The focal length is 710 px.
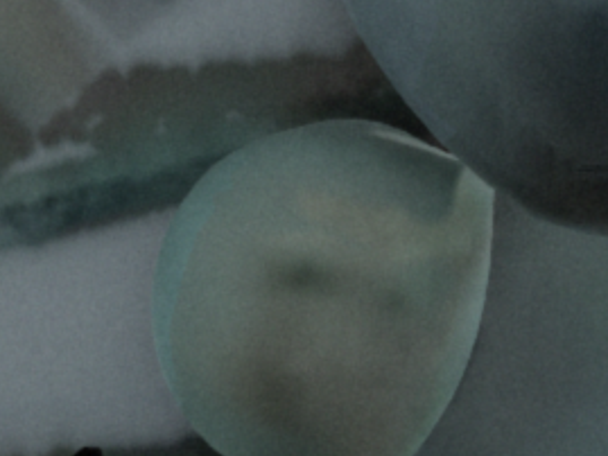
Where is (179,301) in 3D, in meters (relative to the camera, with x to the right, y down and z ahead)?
(-0.031, 0.019, 0.185)

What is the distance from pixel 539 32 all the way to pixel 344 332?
81 millimetres

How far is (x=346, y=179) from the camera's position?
18.4 cm

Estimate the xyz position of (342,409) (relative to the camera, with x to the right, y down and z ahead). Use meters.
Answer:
(0.009, 0.042, 0.166)

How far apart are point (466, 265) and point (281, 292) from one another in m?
0.05

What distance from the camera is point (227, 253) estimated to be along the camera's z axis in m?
0.18

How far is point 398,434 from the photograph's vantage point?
16.9 cm

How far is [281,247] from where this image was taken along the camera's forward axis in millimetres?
172

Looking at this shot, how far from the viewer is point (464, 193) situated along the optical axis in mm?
177

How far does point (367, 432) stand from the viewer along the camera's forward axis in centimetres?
16.6

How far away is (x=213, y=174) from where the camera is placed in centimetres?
20.2

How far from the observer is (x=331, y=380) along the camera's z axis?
16.7 cm

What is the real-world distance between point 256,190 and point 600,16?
97mm

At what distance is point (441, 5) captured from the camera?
133mm

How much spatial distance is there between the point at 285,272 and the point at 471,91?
0.229 ft

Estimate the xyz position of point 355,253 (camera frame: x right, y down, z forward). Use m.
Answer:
(0.013, 0.006, 0.170)

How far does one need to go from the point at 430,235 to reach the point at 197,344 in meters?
0.06
